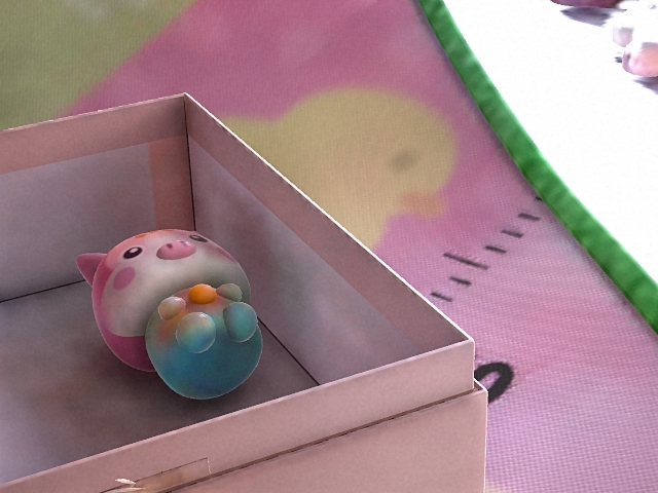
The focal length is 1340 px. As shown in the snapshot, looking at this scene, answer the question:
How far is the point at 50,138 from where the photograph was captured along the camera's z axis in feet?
1.536

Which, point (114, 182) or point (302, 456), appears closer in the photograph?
point (302, 456)

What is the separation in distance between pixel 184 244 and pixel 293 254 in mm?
35

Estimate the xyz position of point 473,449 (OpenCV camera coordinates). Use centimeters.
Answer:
(3.7, 5.2, 34.5)

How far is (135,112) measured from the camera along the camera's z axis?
0.479 meters

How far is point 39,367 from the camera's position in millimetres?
447

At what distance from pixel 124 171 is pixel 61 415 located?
10.4 cm

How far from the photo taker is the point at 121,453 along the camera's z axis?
0.975 ft

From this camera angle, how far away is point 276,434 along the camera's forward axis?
31.6cm

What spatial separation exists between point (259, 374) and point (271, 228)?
4.8cm

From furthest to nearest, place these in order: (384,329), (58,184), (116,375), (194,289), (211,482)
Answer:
(58,184) → (116,375) → (194,289) → (384,329) → (211,482)

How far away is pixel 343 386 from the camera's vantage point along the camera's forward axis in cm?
31.9

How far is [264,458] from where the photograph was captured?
317 mm

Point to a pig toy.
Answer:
[141, 313]

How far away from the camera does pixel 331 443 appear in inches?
12.65

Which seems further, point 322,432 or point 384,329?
point 384,329

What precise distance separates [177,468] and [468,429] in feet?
0.258

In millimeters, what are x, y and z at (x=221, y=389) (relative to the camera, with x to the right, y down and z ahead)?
(-34, 45, 420)
